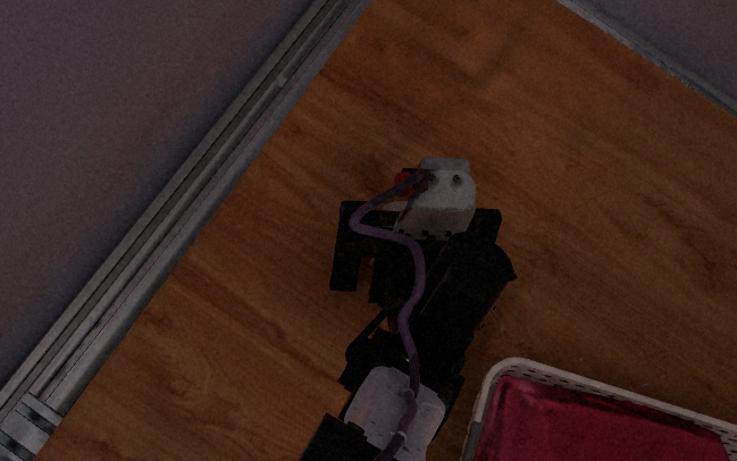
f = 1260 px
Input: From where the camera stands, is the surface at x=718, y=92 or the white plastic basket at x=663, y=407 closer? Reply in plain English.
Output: It's the white plastic basket at x=663, y=407.
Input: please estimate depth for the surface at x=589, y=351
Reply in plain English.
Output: Its depth is about 119.6 cm.
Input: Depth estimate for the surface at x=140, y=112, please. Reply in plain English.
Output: About 101.5 cm.
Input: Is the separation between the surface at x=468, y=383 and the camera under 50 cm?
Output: No.
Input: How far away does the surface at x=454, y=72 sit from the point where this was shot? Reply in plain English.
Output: It's about 126.0 cm away.
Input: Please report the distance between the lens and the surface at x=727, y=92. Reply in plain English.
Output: Somewhere near 131.6 cm.
